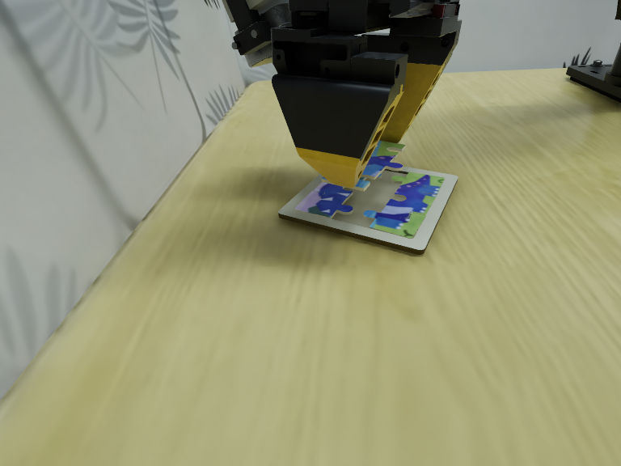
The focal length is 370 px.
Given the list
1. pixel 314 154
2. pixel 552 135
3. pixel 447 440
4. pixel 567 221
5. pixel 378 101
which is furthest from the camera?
pixel 552 135

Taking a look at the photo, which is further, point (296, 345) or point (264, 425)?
point (296, 345)

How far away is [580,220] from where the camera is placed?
0.243m

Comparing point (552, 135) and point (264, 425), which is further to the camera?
point (552, 135)

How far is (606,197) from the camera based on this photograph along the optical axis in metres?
0.265

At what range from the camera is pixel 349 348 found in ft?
0.553

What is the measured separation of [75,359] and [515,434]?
18.4 cm

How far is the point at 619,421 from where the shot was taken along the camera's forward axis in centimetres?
13.7

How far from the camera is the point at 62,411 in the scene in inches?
5.88

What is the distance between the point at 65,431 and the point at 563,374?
0.649ft

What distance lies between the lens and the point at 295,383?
15.5 centimetres

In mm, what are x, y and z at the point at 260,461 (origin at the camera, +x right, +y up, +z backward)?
(-17, -80, -131)

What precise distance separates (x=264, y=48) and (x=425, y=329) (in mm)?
194

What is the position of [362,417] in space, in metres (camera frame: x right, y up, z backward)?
(0.020, -0.070, -0.142)

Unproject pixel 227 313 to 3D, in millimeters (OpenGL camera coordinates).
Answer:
(-42, -41, -189)

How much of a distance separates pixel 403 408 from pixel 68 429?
0.129 m

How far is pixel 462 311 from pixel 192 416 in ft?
0.428

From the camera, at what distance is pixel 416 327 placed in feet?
0.580

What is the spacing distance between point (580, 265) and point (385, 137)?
15.2cm

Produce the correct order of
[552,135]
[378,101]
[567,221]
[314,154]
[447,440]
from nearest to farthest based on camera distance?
1. [447,440]
2. [378,101]
3. [314,154]
4. [567,221]
5. [552,135]

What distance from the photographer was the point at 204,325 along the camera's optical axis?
0.600ft

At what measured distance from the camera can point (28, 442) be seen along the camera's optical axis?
0.458ft

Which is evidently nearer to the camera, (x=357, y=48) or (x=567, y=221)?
(x=357, y=48)
